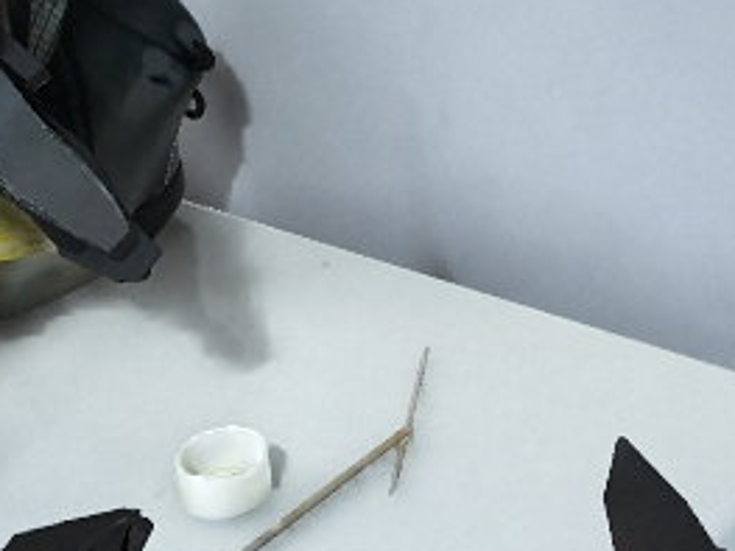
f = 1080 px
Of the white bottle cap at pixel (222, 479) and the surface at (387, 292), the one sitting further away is the surface at (387, 292).
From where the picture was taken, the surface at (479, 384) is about 436 mm away.
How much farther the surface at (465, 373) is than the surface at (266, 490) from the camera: 64 mm.
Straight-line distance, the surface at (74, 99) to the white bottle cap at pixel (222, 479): 240 mm.
